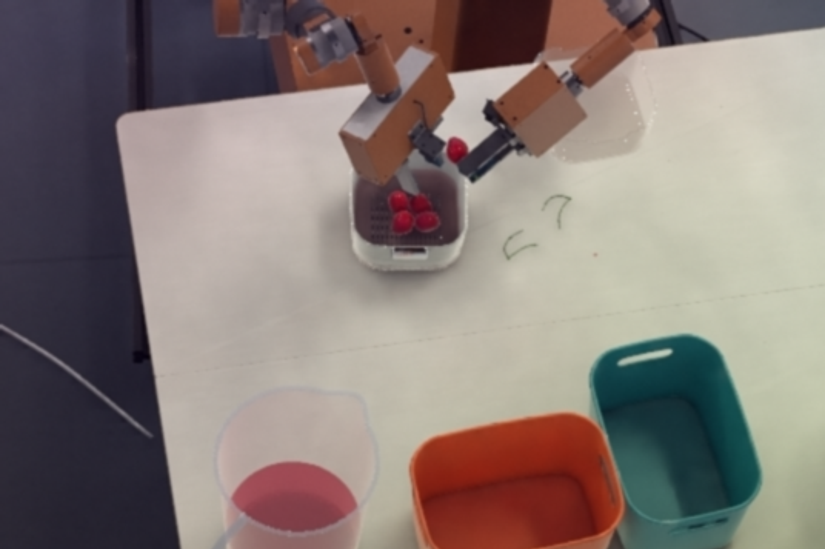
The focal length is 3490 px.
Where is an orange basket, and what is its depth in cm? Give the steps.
Pixel: (465, 489)
Edges: (414, 525), (620, 484)
Apparent size = sqrt((620 - 414)^2 + (525 - 484)^2) = 210 px
Actual size: about 25.9 cm
Distance = focal length * actual size / apparent size = 3490 * 25.9 / 210 = 430.4 cm
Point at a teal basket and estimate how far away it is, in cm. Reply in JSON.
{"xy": [674, 495], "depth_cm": 444.6}
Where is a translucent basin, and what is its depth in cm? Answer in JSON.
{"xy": [376, 209], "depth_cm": 457.6}
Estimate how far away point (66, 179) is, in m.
5.493
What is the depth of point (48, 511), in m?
5.224
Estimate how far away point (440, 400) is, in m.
4.487
